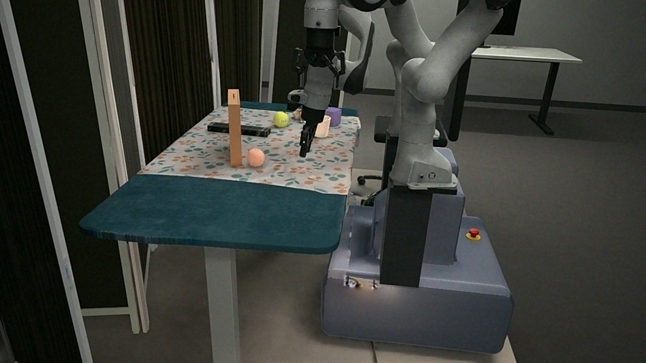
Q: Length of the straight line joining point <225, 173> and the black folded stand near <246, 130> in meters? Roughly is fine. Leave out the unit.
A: 0.4
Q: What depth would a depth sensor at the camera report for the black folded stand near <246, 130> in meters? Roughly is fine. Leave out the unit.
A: 1.9
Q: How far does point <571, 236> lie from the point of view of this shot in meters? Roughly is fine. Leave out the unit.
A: 2.7
